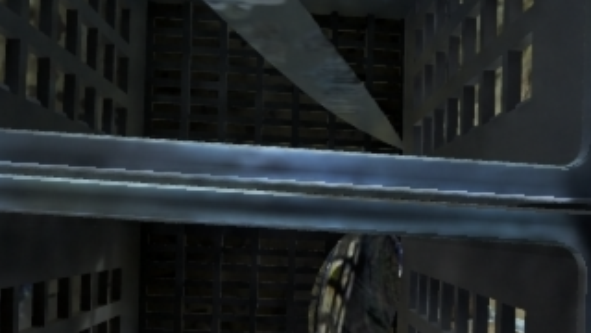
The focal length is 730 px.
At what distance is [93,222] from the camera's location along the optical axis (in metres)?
0.180

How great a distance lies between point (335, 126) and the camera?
0.742 ft

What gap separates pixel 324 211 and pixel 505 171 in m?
0.022

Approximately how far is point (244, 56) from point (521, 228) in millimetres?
158

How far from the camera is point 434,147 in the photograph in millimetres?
178

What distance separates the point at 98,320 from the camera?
18.5 centimetres

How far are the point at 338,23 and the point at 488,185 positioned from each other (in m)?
0.155

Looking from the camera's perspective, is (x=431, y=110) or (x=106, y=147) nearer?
(x=106, y=147)

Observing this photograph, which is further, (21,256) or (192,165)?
(21,256)

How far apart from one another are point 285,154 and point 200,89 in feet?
0.497

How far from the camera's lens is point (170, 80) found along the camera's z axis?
0.230 meters

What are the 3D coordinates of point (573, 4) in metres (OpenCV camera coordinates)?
(0.036, -0.021, 0.092)

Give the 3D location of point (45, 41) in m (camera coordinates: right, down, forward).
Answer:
(-0.048, -0.024, 0.149)

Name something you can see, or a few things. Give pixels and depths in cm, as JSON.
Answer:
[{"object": "silver utensil", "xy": [372, 274], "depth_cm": 21.7}]

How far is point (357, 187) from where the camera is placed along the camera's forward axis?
8.5 centimetres

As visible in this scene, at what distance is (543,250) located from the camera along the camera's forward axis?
0.098 metres

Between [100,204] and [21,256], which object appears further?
[21,256]

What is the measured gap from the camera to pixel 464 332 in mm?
146
